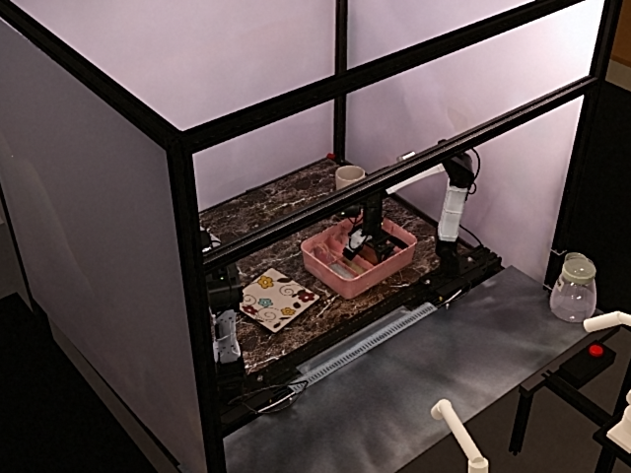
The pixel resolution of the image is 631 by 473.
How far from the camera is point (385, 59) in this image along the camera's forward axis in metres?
1.595

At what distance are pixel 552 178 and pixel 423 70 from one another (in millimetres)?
554

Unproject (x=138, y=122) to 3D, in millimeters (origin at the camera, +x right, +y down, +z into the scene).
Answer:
(-301, -193, 1451)

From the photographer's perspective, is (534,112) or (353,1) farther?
(353,1)

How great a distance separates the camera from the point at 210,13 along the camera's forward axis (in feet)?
8.320

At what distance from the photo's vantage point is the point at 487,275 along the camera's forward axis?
2.681m

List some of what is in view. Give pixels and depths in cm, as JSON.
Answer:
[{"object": "clear water jug", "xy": [583, 297], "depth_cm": 236.8}, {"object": "flowered square slab", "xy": [275, 302], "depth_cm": 249.9}]

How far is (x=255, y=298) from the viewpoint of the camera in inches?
98.92

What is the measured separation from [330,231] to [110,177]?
3.585 feet

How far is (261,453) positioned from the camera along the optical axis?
6.794 ft

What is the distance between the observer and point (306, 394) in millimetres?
2225

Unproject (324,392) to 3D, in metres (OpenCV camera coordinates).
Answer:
(0.025, 0.410, 2.228)

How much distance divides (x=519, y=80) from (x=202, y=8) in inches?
37.09

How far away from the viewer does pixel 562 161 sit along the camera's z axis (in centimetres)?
231.2

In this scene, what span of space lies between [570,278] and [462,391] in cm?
45.7

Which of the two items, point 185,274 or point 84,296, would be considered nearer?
point 185,274

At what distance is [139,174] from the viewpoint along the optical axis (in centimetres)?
154.9

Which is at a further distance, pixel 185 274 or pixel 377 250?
pixel 377 250
